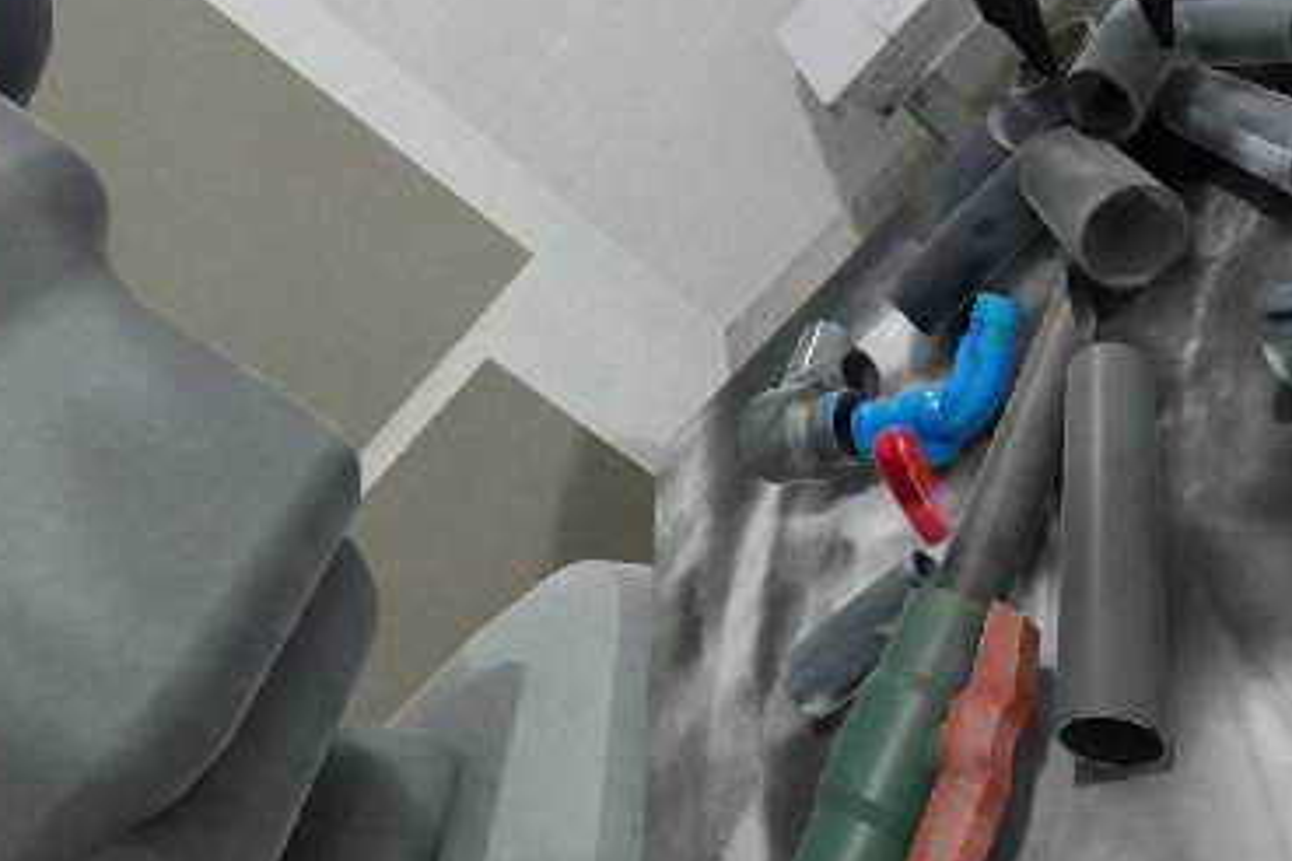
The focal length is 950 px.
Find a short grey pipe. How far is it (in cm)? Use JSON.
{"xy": [1132, 680], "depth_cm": 22.1}
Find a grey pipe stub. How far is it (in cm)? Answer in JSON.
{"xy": [1111, 236], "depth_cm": 38.2}
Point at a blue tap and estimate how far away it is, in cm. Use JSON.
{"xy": [810, 442], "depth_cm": 40.4}
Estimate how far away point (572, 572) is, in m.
0.67
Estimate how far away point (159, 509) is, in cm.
34.1
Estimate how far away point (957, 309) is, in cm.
43.9
